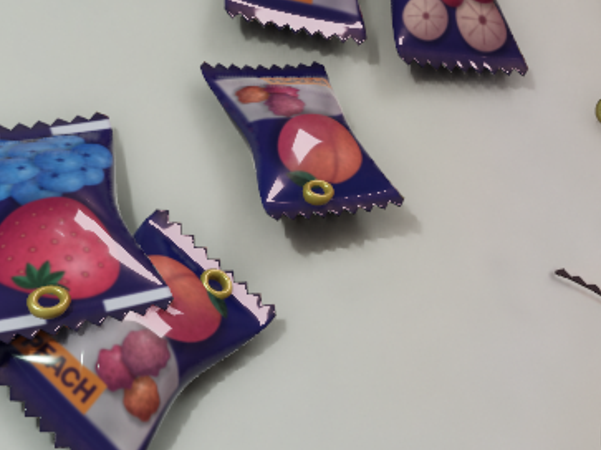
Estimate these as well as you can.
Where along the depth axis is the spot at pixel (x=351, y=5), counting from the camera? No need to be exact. Approximately 32cm
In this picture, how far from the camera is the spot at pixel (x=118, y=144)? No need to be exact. Approximately 29cm
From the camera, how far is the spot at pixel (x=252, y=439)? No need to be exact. Approximately 26cm
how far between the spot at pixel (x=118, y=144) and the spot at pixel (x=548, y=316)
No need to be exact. Approximately 11cm
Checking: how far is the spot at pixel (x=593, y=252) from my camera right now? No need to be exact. Approximately 32cm
